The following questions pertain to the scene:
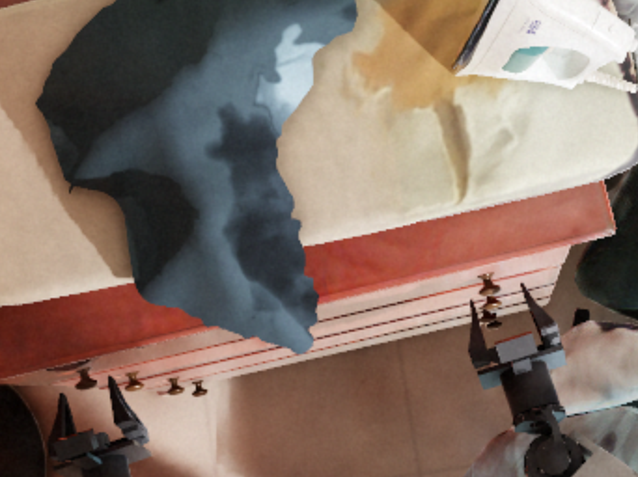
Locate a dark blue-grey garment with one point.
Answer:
[198, 196]

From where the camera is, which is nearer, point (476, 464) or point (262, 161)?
point (262, 161)

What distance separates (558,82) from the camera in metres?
1.377

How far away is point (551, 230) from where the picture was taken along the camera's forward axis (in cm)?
142.0

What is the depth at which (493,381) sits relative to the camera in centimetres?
164.4

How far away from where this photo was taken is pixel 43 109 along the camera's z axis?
1435 millimetres

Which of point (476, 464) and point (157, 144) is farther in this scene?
point (476, 464)

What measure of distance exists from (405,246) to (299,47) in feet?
0.756

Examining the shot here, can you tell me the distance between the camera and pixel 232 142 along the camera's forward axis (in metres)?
1.361

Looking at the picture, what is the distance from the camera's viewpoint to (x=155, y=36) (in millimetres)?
1378

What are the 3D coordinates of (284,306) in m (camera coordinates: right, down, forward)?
(-0.033, 0.066, 1.351)

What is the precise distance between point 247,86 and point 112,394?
490 mm

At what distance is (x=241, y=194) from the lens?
135.0cm

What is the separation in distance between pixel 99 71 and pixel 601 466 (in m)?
0.678

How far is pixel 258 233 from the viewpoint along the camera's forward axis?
1.353 m

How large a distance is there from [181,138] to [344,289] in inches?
9.41

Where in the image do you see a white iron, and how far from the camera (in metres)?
(521, 0), 1.186 metres

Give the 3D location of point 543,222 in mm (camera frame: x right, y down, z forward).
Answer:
(227, -16, 1422)
